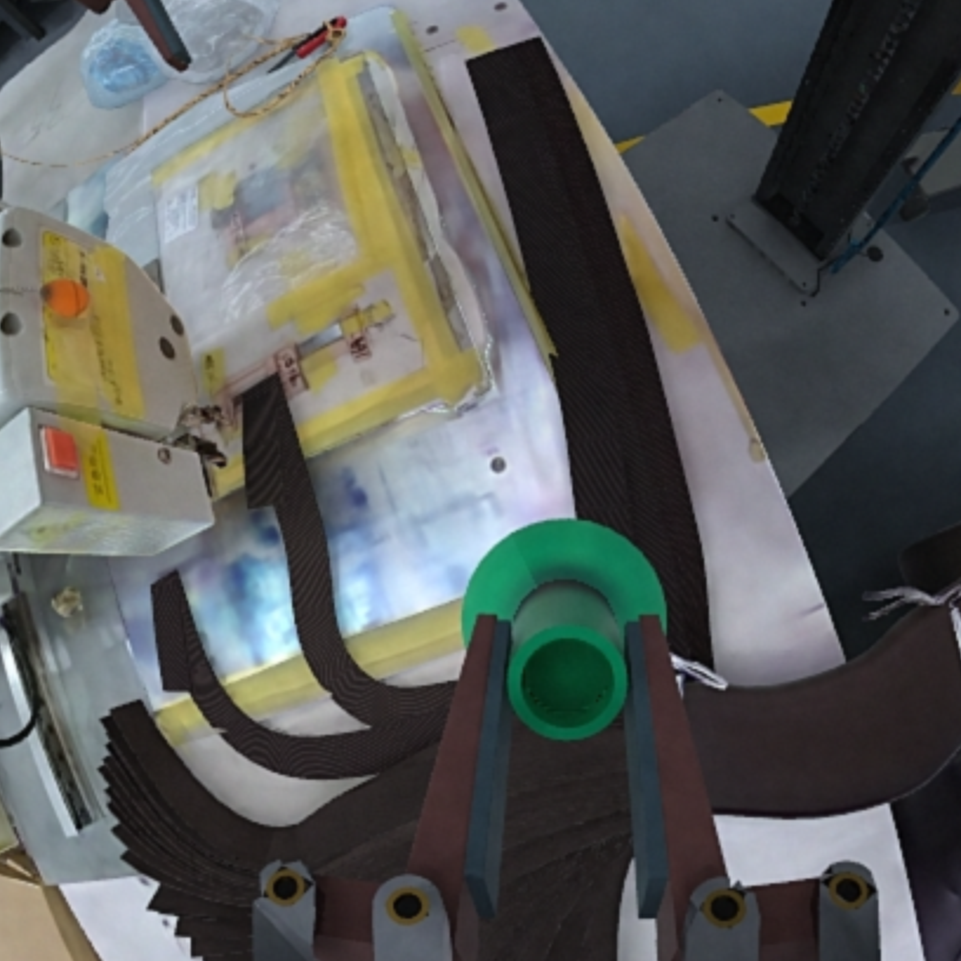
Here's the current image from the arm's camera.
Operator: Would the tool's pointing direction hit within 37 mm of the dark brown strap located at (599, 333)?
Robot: Yes
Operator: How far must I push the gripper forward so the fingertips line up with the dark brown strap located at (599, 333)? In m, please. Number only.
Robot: 0.321
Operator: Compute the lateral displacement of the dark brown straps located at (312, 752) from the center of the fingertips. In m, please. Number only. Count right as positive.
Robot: -0.192
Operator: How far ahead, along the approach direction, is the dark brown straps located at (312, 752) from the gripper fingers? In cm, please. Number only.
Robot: 15.5
